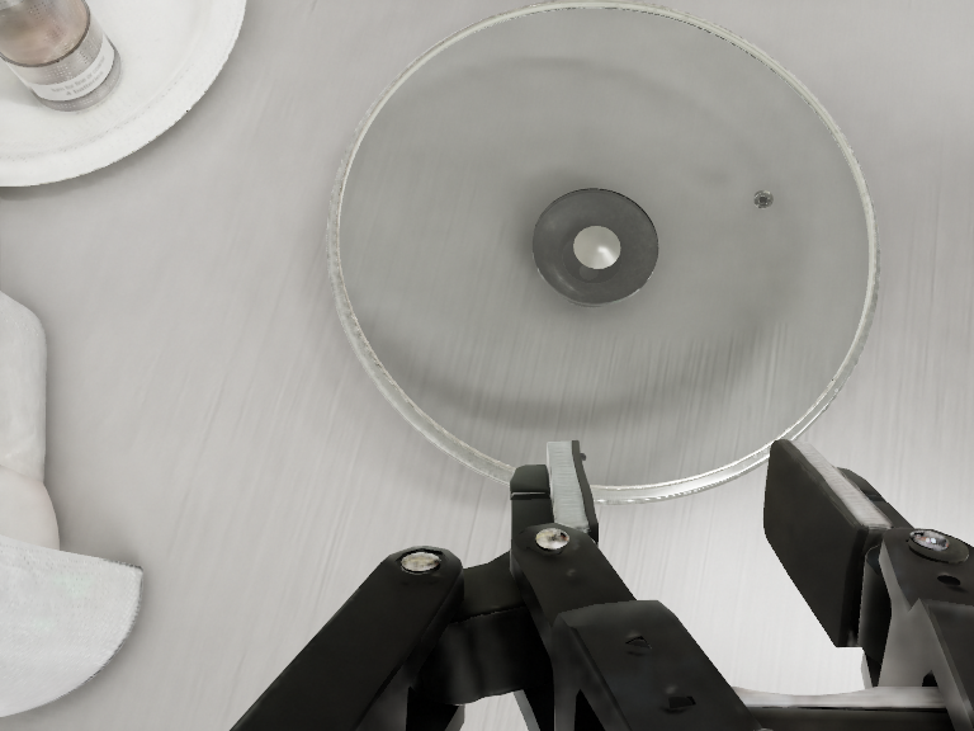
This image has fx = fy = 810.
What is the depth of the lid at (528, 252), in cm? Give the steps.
Actual span ≈ 24.5 cm
Opposite edges: (327, 252), (879, 252)
Span in pixels = 879 - 327 = 552 px
Distance from the camera = focal length × actual span / span in pixels = 810 × 24.5 / 552 = 36.0 cm
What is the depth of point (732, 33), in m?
0.38
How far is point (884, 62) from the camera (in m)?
0.44
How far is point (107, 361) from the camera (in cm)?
39.6
